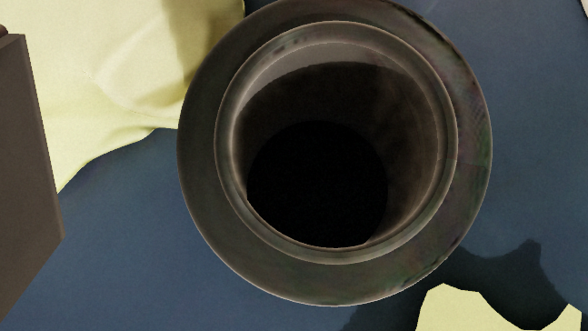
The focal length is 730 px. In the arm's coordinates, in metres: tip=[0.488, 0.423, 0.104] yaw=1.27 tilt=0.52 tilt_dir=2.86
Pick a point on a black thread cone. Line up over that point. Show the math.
Black thread cone: at (394, 53)
Going straight down, the gripper lands at: (371, 191)
Error right in the image: about 0.003 m
Error up in the image: about 0.014 m
Image right, in the arm's axes = (cos(yaw), sin(yaw)) = (cos(1.27), sin(1.27)) = (0.296, 0.955)
Image up, in the arm's axes = (-sin(yaw), cos(yaw)) = (-0.955, 0.296)
Move = error right * image right + error up * image up = 0.003 * (0.296, 0.955) + 0.014 * (-0.955, 0.296) = (-0.012, 0.007) m
New position = tip + move = (0.488, 0.423) + (-0.012, 0.007) = (0.476, 0.430) m
Distance to move = sqrt((-0.012)^2 + 0.007^2) = 0.014 m
Lined up already (within 0.02 m)? 0.014 < 0.02, so yes
